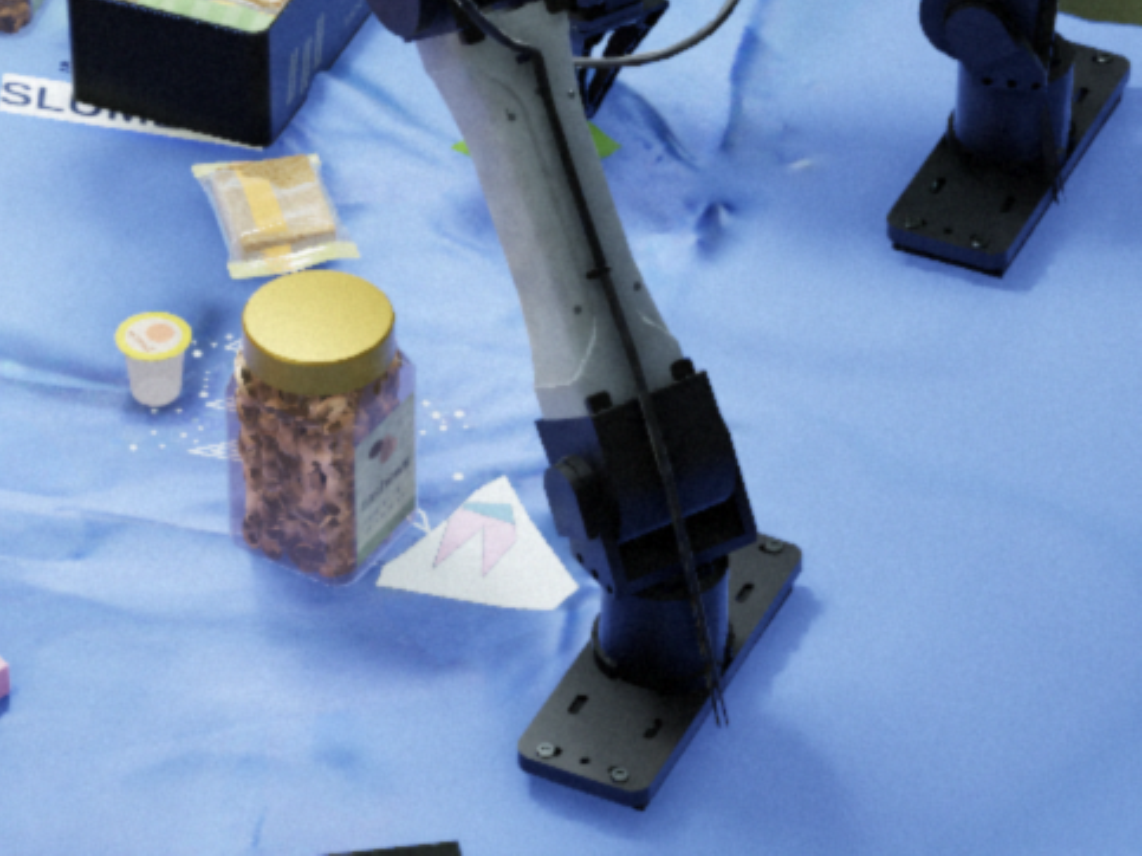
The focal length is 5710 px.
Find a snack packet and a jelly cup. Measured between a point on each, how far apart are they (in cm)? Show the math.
Snack packet: pixel (299, 223), depth ≈ 307.9 cm
Jelly cup: pixel (147, 365), depth ≈ 297.7 cm
Gap in the image plane ≈ 10.8 cm
Depth gap = 307.9 - 297.7 = 10.2 cm
Distance = √(gap in the image plane² + depth gap²) = √(10.8² + 10.2²) = 14.9 cm
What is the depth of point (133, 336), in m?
2.98
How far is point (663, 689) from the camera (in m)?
2.77
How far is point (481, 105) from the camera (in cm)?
271.7
